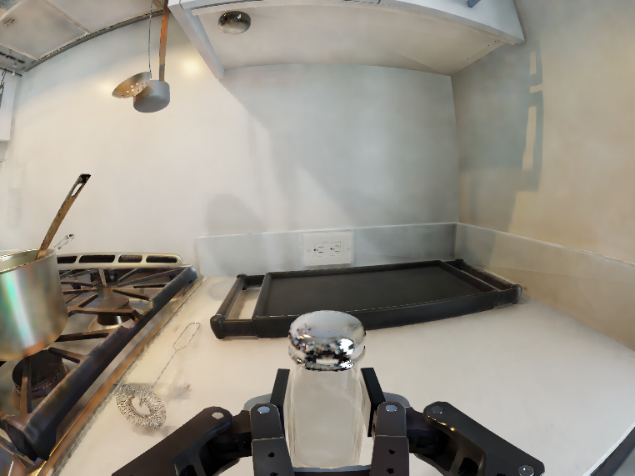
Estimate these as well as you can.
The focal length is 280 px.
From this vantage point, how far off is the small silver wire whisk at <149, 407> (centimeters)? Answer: 17.4 cm
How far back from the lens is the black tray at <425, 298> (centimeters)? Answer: 41.6 cm
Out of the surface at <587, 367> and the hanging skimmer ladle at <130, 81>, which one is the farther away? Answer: the hanging skimmer ladle at <130, 81>
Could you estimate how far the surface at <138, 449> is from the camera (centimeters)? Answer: 15.3 cm
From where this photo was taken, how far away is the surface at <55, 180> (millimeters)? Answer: 578 mm
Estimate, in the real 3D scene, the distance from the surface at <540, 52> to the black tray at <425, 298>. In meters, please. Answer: 0.516 m
